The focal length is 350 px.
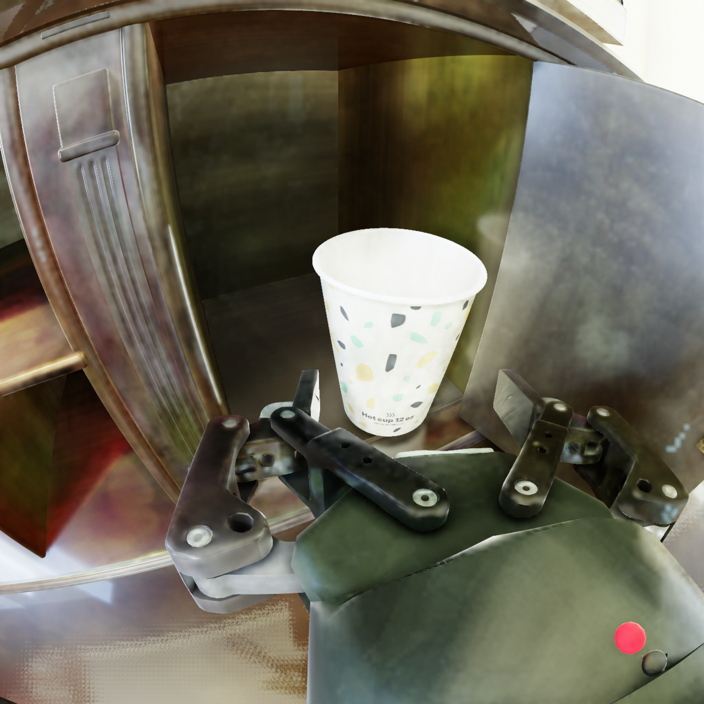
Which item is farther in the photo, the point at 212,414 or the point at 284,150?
the point at 284,150

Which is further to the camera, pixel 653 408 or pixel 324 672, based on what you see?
pixel 653 408

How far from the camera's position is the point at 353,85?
0.837 feet

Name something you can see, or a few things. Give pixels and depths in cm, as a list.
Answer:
- paper cup (373, 284): 22.7 cm

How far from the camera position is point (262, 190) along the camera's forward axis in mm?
316

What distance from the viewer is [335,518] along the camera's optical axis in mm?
76

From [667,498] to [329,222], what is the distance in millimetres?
374

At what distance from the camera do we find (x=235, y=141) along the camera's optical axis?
27.4cm

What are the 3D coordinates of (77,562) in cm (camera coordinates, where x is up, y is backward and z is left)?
(-12.9, -14.2, 16.7)

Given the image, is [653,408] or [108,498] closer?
[653,408]

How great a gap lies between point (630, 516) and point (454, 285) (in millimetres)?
157

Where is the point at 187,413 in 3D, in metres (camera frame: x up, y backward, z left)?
(-0.025, -0.134, 0.068)

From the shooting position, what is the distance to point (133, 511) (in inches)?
6.97

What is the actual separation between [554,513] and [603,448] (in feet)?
0.221

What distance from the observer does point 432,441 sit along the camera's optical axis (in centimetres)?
22.8

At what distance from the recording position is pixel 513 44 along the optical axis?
91 millimetres

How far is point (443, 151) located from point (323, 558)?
22.4cm

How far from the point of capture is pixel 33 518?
144mm
